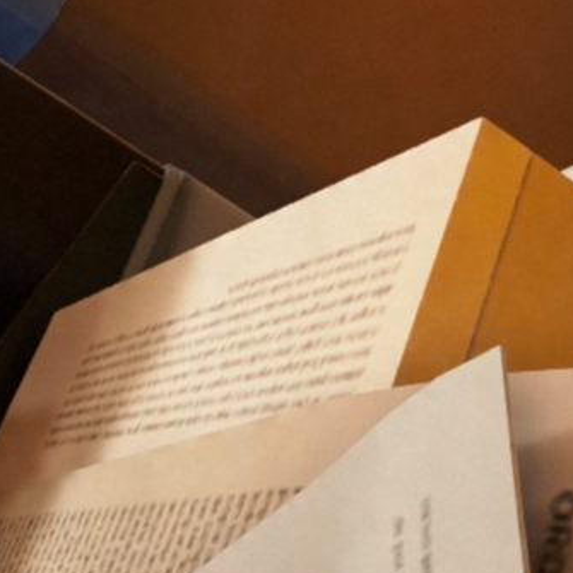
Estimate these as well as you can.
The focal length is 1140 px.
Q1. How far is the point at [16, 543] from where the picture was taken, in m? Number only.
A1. 0.294

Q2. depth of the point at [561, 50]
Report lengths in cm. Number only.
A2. 69.6

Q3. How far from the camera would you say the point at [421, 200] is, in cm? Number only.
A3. 22.4

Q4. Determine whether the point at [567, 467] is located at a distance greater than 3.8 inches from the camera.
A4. Yes.

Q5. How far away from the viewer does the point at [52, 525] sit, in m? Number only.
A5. 0.279

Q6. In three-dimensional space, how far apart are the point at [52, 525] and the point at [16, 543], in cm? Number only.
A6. 2.0

